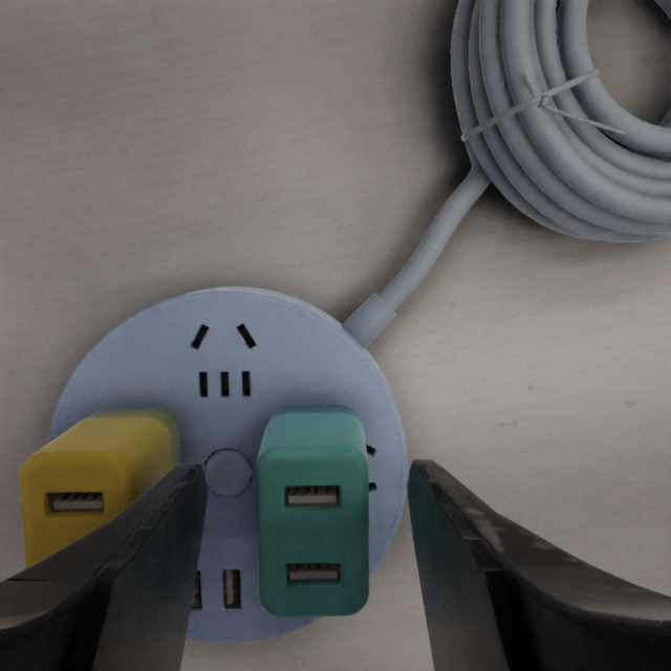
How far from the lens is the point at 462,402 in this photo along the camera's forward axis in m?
0.212

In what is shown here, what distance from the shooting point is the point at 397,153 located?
0.203 m

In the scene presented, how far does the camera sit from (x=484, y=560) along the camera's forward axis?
87mm

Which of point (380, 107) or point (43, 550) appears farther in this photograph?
point (380, 107)

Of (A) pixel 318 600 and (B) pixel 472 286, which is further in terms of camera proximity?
(B) pixel 472 286

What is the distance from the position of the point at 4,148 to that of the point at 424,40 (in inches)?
5.60

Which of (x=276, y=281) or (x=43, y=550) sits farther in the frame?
(x=276, y=281)

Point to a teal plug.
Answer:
(290, 464)

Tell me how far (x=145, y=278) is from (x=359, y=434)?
3.87 inches

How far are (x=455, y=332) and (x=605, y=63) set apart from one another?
0.101m

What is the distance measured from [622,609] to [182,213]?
17.7cm

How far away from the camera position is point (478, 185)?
0.186 meters

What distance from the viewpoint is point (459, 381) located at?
0.692ft

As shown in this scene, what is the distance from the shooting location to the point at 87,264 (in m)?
0.205

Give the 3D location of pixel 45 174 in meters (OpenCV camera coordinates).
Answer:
(-0.096, -0.053, 0.201)

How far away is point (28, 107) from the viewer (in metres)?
0.199

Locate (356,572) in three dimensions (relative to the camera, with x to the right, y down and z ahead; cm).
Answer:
(0.5, 5.4, 13.8)

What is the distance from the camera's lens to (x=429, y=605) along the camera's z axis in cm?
12.5
